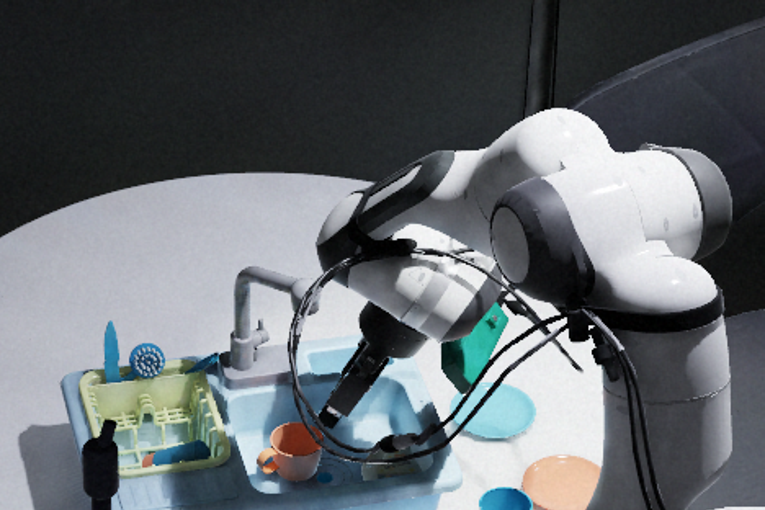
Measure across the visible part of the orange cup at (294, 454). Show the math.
True span ≈ 6.0 cm
Edge pixels: (269, 439), (316, 467)
Apparent span = √((316 - 269)² + (467 - 439)²) = 55 px
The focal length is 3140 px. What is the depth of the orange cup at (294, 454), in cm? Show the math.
Distance from the camera = focal length · true span / apparent span = 3140 · 6.0 / 55 = 342.5 cm
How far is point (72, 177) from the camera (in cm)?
426.8
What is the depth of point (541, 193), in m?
2.705
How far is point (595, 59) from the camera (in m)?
4.459
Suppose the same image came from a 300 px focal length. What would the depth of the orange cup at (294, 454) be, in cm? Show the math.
Distance from the camera = focal length · true span / apparent span = 300 · 6.0 / 55 = 32.7 cm
